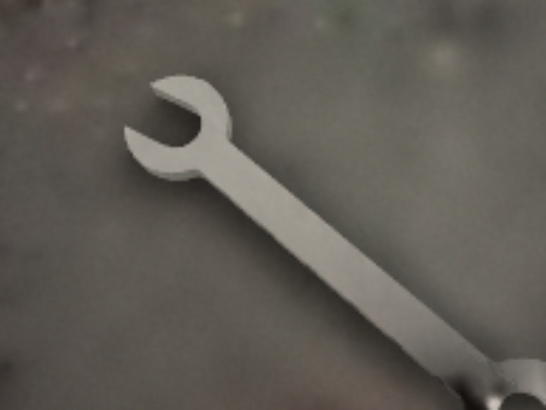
### Depth of the grey open end spanner @ (250, 182) from the viewer (centimetres)? Round it.
About 19 centimetres

### How distant is the spot at pixel (357, 258) from the grey open end spanner @ (250, 182) (centimetres)? Round it.
About 3 centimetres

### Compute the depth of the spot at pixel (357, 258) in camera coordinates. I need it in centimetres. Round it.
About 18 centimetres

### What's the length of the vector from the spot at pixel (244, 171) to the spot at pixel (295, 238) (centimetres)? Round it.
About 2 centimetres

### How long would a straight line from the spot at pixel (397, 320) to the spot at pixel (196, 83) be (centimetres)? Round it.
About 8 centimetres

### Quick one: depth of the spot at pixel (247, 185) (centimetres)? Round it.
About 19 centimetres

### Order the spot at pixel (196, 83) and the spot at pixel (544, 391) by distance to the camera: which is closest?
The spot at pixel (544, 391)

